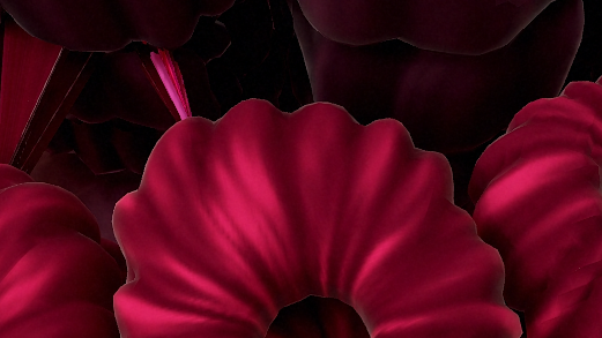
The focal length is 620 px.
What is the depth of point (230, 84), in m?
0.171
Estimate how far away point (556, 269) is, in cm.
11.4
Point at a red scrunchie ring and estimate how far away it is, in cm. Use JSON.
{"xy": [258, 172], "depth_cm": 12.4}
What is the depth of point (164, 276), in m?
0.117
